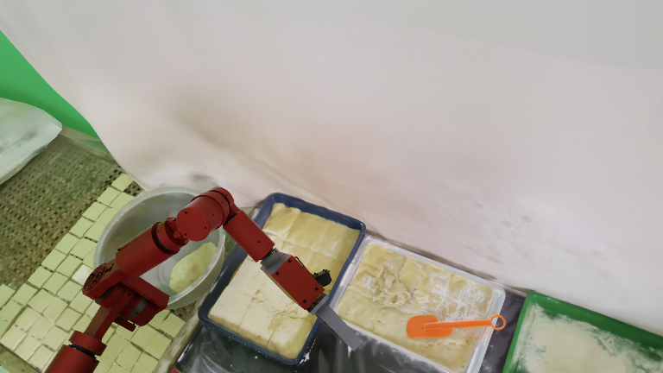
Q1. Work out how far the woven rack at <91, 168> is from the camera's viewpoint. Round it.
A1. 1.40 m

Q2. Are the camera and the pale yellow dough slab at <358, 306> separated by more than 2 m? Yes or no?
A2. no

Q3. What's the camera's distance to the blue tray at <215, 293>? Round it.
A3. 1.08 m

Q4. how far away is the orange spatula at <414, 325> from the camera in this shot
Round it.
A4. 0.97 m

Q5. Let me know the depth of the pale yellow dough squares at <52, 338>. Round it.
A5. 1.13 m

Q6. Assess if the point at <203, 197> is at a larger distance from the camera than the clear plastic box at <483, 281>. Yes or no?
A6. no

